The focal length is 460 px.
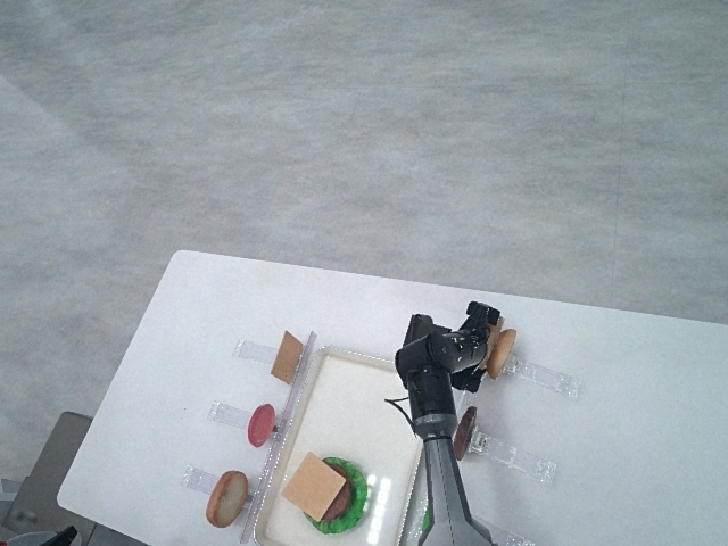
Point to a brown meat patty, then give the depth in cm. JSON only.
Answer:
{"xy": [342, 496], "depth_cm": 76.3}

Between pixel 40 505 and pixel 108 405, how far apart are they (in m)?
0.585

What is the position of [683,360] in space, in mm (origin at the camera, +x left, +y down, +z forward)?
(-531, 145, 770)

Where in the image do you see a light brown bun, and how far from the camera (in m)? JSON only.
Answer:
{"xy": [496, 365], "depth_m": 0.761}

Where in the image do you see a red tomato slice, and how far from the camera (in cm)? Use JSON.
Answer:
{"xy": [263, 420], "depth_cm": 85.3}

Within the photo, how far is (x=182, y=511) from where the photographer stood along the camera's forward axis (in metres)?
0.875

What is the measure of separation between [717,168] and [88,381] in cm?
264.3

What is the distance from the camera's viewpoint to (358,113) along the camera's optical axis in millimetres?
2303

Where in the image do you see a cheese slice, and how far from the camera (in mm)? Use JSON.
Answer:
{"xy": [312, 484], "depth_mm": 784}

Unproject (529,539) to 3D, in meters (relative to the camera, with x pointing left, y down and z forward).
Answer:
(-0.256, 0.412, 0.714)

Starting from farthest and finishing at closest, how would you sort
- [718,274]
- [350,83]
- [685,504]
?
[350,83] → [718,274] → [685,504]

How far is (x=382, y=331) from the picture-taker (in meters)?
0.933

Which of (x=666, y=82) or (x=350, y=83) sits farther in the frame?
(x=350, y=83)

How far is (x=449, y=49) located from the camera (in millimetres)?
2338

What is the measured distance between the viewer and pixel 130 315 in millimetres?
2102

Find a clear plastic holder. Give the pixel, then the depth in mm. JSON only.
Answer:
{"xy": [487, 448], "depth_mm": 782}

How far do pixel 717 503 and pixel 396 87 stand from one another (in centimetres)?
210.5

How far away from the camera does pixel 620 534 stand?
68.8cm

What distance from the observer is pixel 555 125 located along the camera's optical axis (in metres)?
1.960

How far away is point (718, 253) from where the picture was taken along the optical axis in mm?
1555

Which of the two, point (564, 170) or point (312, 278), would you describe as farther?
point (564, 170)

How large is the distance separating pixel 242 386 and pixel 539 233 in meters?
1.276
